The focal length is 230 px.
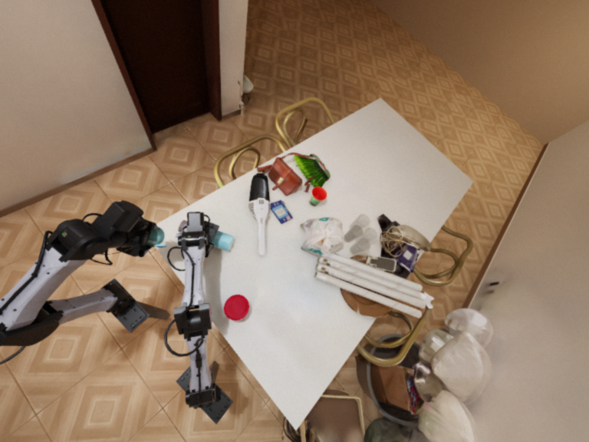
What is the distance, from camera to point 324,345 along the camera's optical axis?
40.66 inches

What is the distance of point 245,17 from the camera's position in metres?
1.701

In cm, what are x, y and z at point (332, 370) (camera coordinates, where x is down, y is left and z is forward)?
(64.4, -16.4, 100.0)

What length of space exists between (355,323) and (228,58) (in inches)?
84.42

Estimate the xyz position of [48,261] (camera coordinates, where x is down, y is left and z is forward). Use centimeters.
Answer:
(8.4, 51.2, 48.2)

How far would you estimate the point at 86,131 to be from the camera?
1.518m

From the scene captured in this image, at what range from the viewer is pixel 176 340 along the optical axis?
151.3 cm

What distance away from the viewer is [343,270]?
1.147m

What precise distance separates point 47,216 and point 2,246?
0.921ft

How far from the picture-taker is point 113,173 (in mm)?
1854

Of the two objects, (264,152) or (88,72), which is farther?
(264,152)

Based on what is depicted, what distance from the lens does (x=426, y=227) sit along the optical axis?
4.865 feet

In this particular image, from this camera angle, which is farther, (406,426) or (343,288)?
(406,426)

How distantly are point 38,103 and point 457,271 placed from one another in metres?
2.542

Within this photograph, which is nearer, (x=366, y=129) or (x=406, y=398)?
(x=406, y=398)

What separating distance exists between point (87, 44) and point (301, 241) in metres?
1.512

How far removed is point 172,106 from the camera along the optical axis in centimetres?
202.1
